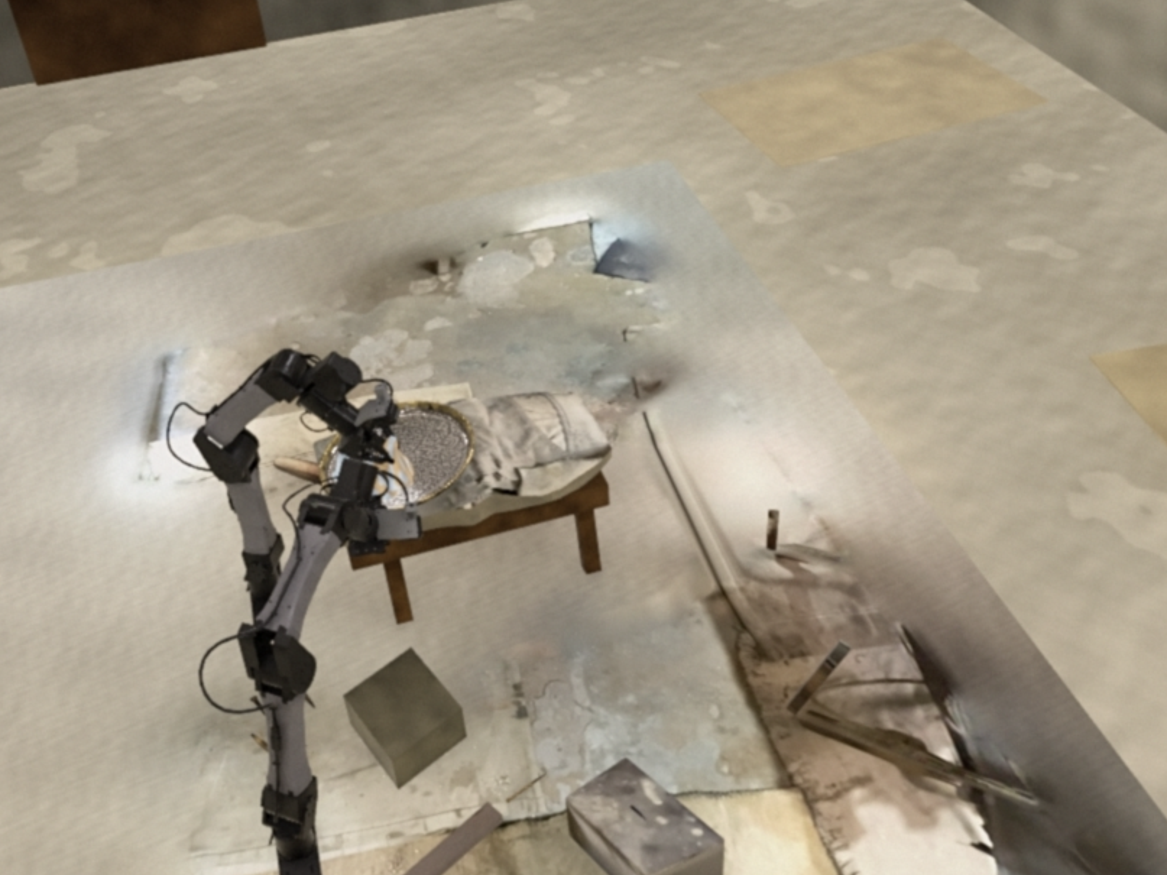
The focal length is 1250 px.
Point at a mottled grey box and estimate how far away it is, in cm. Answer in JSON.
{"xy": [667, 838], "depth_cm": 198.4}
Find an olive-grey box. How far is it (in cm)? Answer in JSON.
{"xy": [392, 706], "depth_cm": 226.1}
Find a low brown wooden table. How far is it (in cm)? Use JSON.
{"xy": [396, 550], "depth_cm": 238.7}
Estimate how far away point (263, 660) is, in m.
1.954
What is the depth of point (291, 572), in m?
1.946
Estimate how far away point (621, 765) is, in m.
2.096
